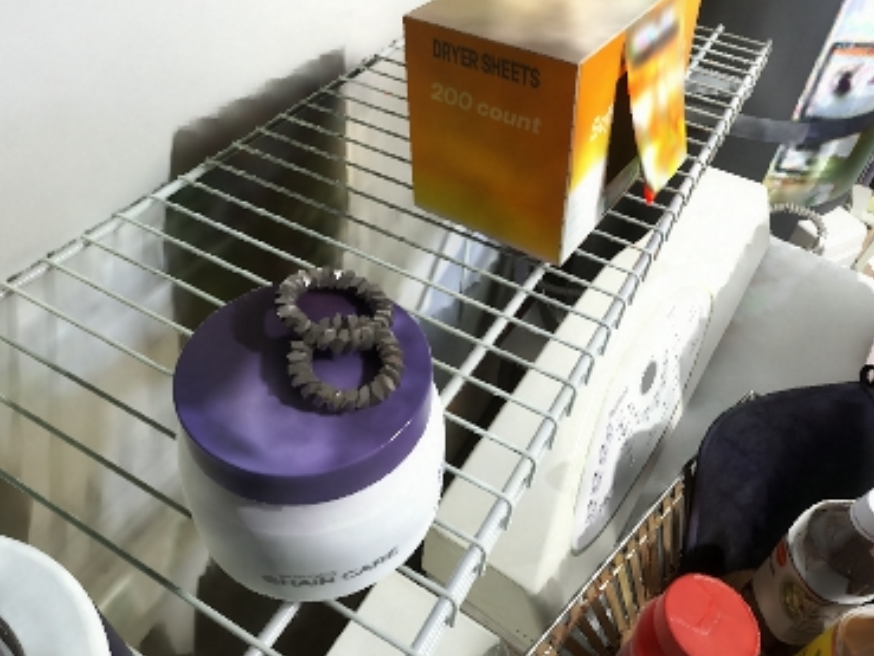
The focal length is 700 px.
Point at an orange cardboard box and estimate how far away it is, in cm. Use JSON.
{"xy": [569, 76], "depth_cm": 33.8}
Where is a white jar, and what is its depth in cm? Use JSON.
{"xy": [377, 531], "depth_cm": 24.5}
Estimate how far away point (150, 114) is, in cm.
46.6
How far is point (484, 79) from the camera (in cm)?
36.8
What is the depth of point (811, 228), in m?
1.14
